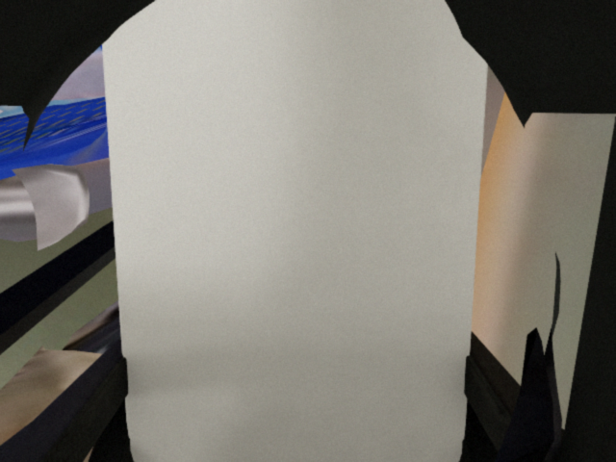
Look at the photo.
**Taking 7 cm as the threshold, is the surface at (131, 350) beyond it from the camera?**
Yes

**How far apart, point to point, are the surface at (605, 324) and the surface at (377, 359)?**
It's about 8.4 cm.

**In this image, which is closer: the surface at (605, 324) or the surface at (166, 289)?**
Looks like the surface at (605, 324).

**How far away from the viewer does the surface at (398, 35) sit?**
Roughly 8.8 cm from the viewpoint.

**Can you tell how far the surface at (254, 324) is from the camera?**
9.7 cm, roughly.

**Between the surface at (254, 324) and the surface at (421, 433), how far is it?**
Around 4.9 cm.

**In this image, is the surface at (421, 433) over 20 cm away from the camera?**
No

